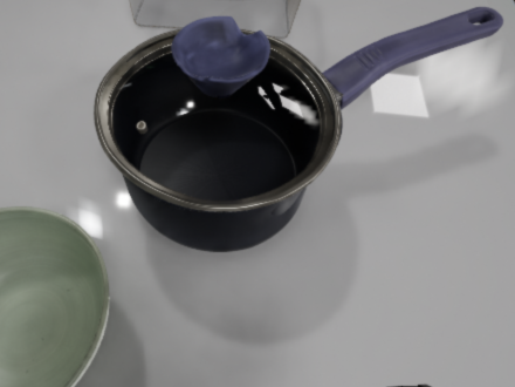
Prompt: How wide is the glass pot lid at column 177, row 89 from the gripper's point of view, in centimetres?
Response: 16.3

Prompt: Along the viewing direction, how far away is the glass pot lid at column 177, row 89, in centimetres?
Response: 23.3

Prompt: Distance, the green bowl at column 19, row 332 to the dark blue saucepan at column 398, row 52, in centimetres?
Response: 33.9

